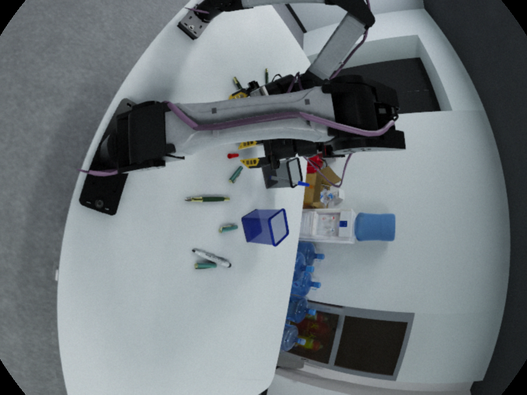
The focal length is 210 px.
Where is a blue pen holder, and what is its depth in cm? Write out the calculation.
Location: (274, 233)
Opposite edges: (243, 228), (288, 227)
Size in pixels = √((288 - 243)² + (228 - 227)²) = 45 px
Actual size ≈ 12.7 cm
Distance from the camera = focal length × actual size / size in pixels = 210 × 12.7 / 45 = 59.3 cm
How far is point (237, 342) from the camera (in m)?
0.55
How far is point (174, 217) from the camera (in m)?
0.41
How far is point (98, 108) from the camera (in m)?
0.97
